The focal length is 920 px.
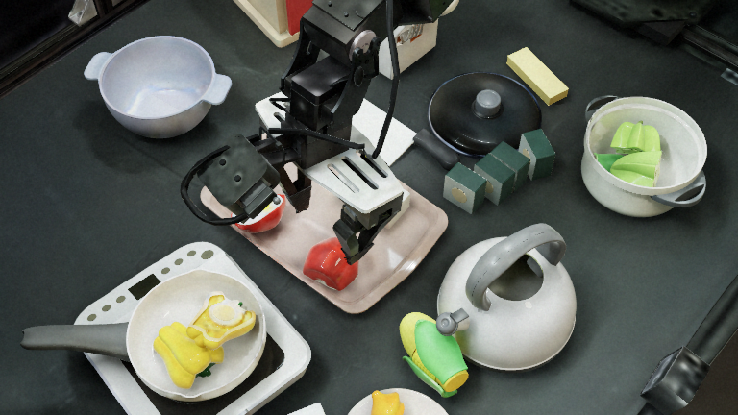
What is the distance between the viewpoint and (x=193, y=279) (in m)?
0.812

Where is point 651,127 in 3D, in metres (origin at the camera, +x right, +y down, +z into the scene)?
(0.285, -0.081, 0.934)

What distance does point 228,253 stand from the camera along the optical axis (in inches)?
35.26

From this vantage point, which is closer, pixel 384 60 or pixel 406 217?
pixel 406 217

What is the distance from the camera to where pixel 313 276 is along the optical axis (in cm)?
86.8

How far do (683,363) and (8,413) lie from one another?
57.7 centimetres

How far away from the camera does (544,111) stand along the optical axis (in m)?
1.000

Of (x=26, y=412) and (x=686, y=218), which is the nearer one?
(x=26, y=412)

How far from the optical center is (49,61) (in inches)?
40.97

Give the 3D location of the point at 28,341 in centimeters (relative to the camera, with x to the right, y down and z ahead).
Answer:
(-27.9, 11.0, 75.7)

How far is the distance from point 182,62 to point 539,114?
1.290 feet

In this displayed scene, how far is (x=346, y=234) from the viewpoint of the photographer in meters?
0.750

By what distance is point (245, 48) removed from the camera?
1.060 m

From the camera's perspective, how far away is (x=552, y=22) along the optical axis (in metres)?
1.082

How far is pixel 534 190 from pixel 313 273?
0.245 m

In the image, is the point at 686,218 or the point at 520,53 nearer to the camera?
the point at 686,218

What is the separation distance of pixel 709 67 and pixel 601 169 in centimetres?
25.8
